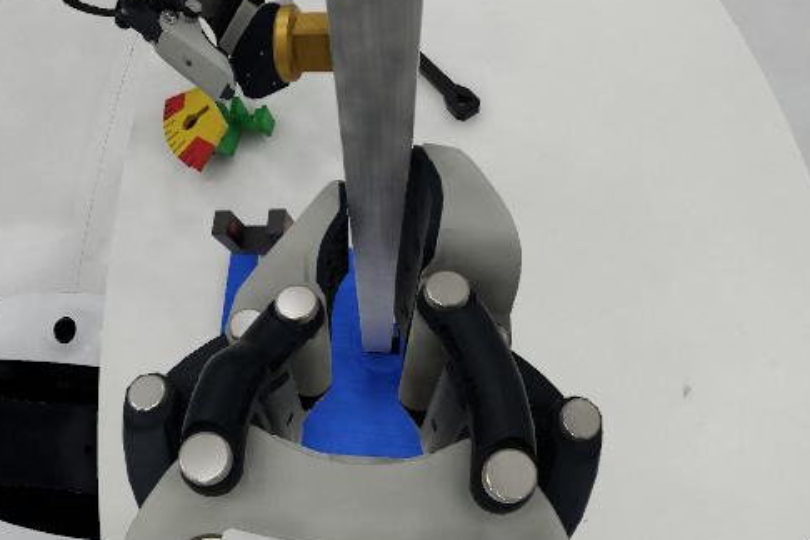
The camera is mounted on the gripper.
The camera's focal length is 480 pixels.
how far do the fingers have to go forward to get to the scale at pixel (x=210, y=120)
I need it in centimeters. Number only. 19
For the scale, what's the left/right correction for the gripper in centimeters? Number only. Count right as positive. -13
